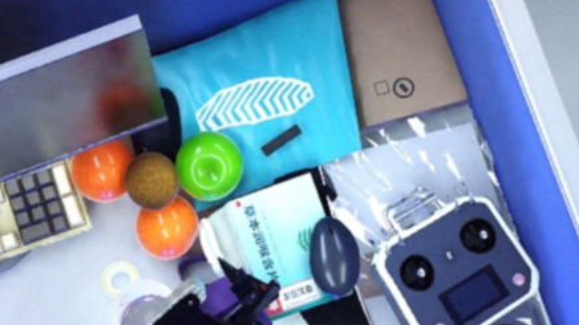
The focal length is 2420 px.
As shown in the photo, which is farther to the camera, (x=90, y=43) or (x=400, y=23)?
(x=400, y=23)

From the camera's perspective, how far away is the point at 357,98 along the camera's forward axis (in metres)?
2.887

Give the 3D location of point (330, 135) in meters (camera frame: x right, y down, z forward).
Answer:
(0.048, -0.031, 2.842)

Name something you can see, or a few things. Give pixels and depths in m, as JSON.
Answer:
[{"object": "dark computer mouse", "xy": [337, 260], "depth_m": 2.745}, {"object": "brown kiwi", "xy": [152, 179], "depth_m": 2.780}, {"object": "black monitor", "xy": [112, 72], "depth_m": 2.496}, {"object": "green apple", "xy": [218, 167], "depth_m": 2.799}]

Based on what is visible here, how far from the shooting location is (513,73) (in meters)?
2.509

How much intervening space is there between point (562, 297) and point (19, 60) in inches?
27.38

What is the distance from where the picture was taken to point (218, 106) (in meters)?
2.850

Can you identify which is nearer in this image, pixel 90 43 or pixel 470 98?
pixel 90 43

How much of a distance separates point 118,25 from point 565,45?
2.407 ft

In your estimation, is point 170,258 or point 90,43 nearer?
point 90,43

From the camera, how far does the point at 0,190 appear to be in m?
2.850

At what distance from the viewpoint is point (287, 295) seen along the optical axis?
2763mm

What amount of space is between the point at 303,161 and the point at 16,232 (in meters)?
0.348

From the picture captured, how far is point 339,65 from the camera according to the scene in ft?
9.395

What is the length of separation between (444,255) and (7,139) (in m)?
0.533

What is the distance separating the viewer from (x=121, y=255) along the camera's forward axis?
2881 millimetres

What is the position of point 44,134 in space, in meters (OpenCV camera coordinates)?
(-0.266, -0.030, 2.622)

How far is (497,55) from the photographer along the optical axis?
101.20 inches
